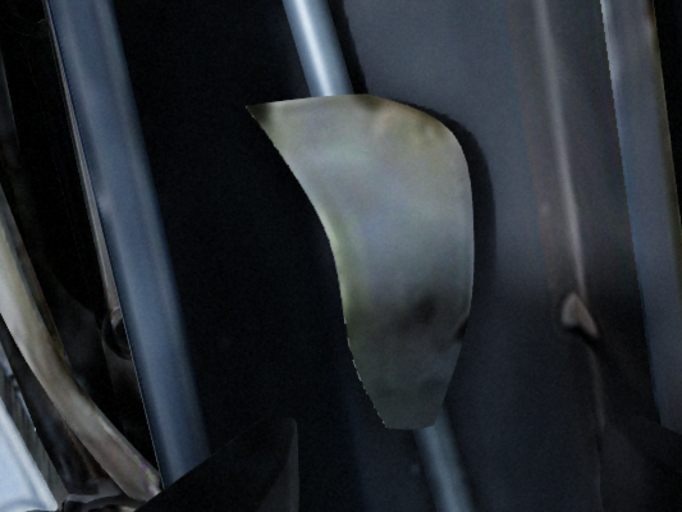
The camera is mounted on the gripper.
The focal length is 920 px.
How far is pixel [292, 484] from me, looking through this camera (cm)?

About 9.6 centimeters from the camera.

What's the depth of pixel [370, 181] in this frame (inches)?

About 7.2 inches.

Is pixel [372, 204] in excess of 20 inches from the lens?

No.

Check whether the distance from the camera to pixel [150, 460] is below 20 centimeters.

No.

